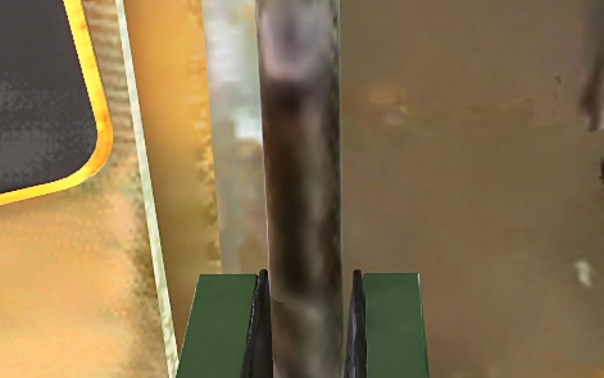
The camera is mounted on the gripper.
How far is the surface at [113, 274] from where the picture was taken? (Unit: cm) 19.3 centimetres
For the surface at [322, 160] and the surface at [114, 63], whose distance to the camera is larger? the surface at [114, 63]
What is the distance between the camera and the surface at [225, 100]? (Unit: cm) 19.7 centimetres
